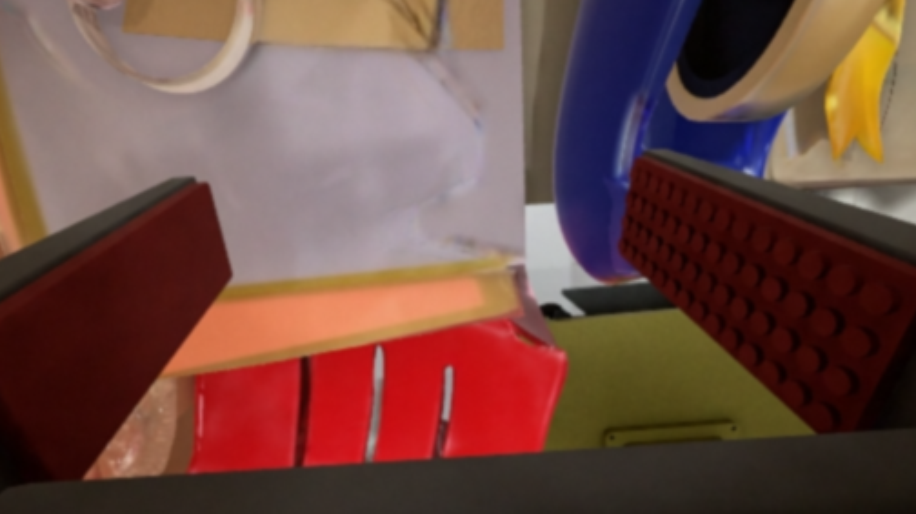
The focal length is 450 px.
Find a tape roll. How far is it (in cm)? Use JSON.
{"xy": [222, 66], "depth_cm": 21.1}
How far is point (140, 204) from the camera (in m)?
0.073
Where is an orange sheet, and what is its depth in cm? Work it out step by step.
Pixel: (375, 309)
Edge pixels: (331, 285), (340, 348)
Size in pixels = √((340 − 331)² + (348 − 285)²) = 64 px
Real size ≈ 3.9 cm
Depth = focal length × real size ÷ size in pixels = 450 × 3.9 ÷ 64 = 27.4 cm
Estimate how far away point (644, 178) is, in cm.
8.5
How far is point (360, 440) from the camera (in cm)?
52.1
